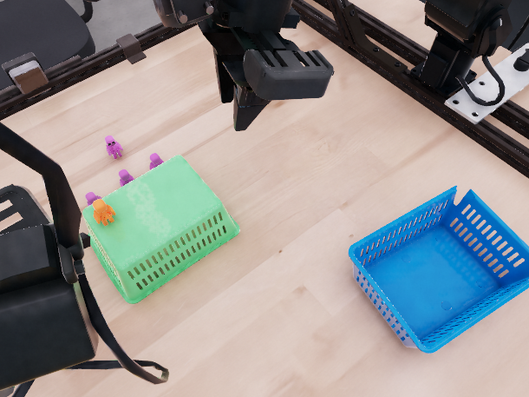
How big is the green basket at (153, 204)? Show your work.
Real size ≈ 15.6 cm
Edge pixels: (100, 262), (209, 188)
Size in pixels = √((209 − 100)² + (262 − 188)²) = 132 px
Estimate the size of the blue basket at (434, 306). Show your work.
Real size ≈ 15.1 cm
Edge pixels: (377, 309), (504, 223)
Size in pixels = √((504 − 377)² + (309 − 223)²) = 153 px
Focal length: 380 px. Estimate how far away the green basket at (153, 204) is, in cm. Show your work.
Distance = focal length × real size ÷ size in pixels = 380 × 15.6 ÷ 132 = 44.9 cm
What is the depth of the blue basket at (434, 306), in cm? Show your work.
Distance = focal length × real size ÷ size in pixels = 380 × 15.1 ÷ 153 = 37.5 cm
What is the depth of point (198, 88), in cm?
58.5
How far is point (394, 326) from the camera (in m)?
0.392
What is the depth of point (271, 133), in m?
0.533
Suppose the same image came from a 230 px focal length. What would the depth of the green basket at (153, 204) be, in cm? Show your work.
Distance = focal length × real size ÷ size in pixels = 230 × 15.6 ÷ 132 = 27.2 cm
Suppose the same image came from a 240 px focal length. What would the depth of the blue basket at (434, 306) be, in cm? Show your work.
Distance = focal length × real size ÷ size in pixels = 240 × 15.1 ÷ 153 = 23.7 cm
